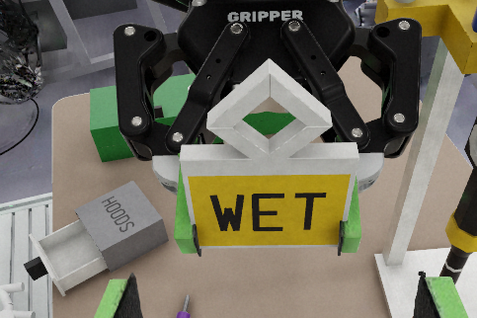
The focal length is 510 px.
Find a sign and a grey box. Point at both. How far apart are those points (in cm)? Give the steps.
Sign: pixel (274, 174), depth ≈ 17.9 cm
Grey box: pixel (94, 237), depth ≈ 62.7 cm
Offset in the image plane ≈ 20.9 cm
Depth offset = 62.7 − 17.9 = 44.8 cm
Total distance = √(offset in the image plane² + depth offset²) = √(20.9² + 44.8²) = 49.4 cm
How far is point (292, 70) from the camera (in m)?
0.225
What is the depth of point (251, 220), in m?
0.199
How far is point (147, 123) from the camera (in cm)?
21.4
